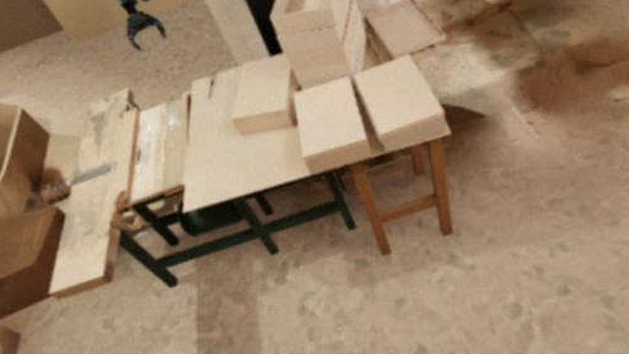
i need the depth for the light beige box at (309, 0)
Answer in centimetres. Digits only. 184
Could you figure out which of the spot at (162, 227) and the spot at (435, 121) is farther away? spot at (162, 227)
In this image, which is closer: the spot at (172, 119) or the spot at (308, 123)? spot at (308, 123)
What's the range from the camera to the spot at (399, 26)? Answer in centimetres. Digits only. 205
